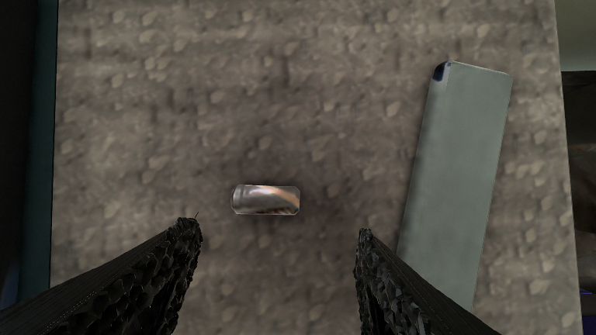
<question>How far does the small silver cylinder @ (274, 197) lie from the point of view of this shot?
Options: 0.083 m | 0.390 m | 0.232 m | 0.138 m</question>
<answer>0.138 m</answer>
<question>How much distance separates the camera from the dark green tablecloth @ (33, 278)?
Options: 0.149 m | 0.080 m</question>
<answer>0.149 m</answer>
<question>Give me the depth of the surface at (452, 191).
Options: 0.071 m | 0.143 m</question>
<answer>0.143 m</answer>
<question>From the camera, how far is the long pale gray tray @ (477, 110)?
Options: 0.087 m | 0.146 m</question>
<answer>0.146 m</answer>
<question>Estimate depth: the surface at (233, 201).
Options: 0.262 m | 0.138 m</question>
<answer>0.138 m</answer>
<question>Does the surface at (584, 226) appear deeper in the image than the surface at (468, 246)?
Options: No | Yes</question>
<answer>Yes</answer>
<question>How far does the surface at (452, 191) sit from the long pale gray tray @ (477, 110)?
Options: 0.048 m | 0.151 m | 0.085 m | 0.266 m</question>
<answer>0.048 m</answer>
